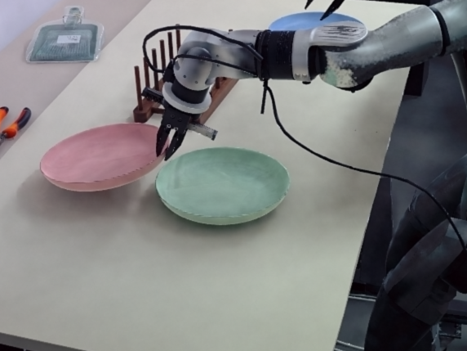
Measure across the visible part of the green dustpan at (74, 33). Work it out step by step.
Real size ~ 13.9 cm
Edge pixels: (34, 33), (104, 33)
Size in the image = 104 - 34 = 70 px
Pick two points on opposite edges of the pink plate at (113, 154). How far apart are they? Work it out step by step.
Real size ~ 18.9 cm
Edge pixels: (42, 173), (169, 141)
Size in the image = sqrt((169 - 42)**2 + (173 - 141)**2) = 131 px
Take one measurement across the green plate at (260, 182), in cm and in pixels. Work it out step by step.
Real size ~ 19.1 cm
Edge pixels: (155, 185), (289, 185)
Size in the image = 289 - 155 = 134 px
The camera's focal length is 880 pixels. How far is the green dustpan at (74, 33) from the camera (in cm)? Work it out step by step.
Depth = focal length * real size / size in the image = 880 * 13.9 / 70 = 174.7 cm
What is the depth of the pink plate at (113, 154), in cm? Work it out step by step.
Depth = focal length * real size / size in the image = 880 * 18.9 / 131 = 127.0 cm
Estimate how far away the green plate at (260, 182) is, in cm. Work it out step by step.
Depth = focal length * real size / size in the image = 880 * 19.1 / 134 = 125.4 cm
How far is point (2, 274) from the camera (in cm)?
112.1
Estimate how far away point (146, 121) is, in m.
1.467
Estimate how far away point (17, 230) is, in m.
1.205
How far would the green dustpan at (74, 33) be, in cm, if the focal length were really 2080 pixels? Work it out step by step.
Depth = focal length * real size / size in the image = 2080 * 13.9 / 70 = 413.0 cm
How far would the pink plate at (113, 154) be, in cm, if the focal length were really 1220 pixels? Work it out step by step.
Depth = focal length * real size / size in the image = 1220 * 18.9 / 131 = 176.0 cm
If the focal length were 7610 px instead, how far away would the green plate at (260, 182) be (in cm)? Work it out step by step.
Depth = focal length * real size / size in the image = 7610 * 19.1 / 134 = 1084.7 cm
